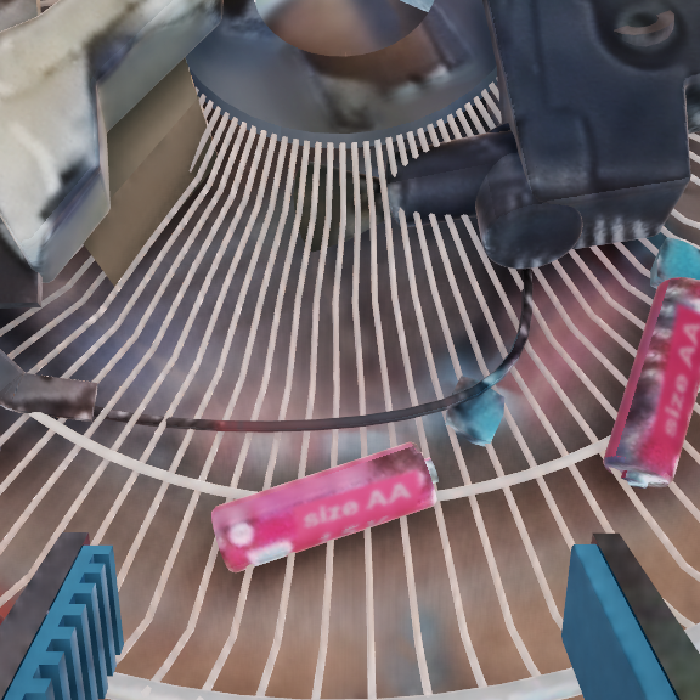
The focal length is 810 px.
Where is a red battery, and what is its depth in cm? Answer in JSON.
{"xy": [404, 483], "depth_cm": 16.2}
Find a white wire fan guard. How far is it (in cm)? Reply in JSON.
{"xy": [379, 106], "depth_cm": 18.8}
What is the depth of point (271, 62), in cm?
19.4
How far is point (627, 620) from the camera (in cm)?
9.2
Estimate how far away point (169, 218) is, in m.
0.196
